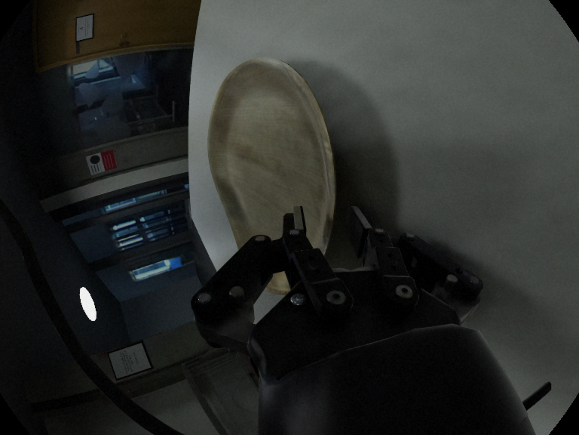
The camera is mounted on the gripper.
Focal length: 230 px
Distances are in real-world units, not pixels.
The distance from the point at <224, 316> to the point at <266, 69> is 19.3 cm.
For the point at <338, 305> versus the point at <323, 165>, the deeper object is the point at <323, 165>.
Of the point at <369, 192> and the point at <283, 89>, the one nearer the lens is the point at <369, 192>.
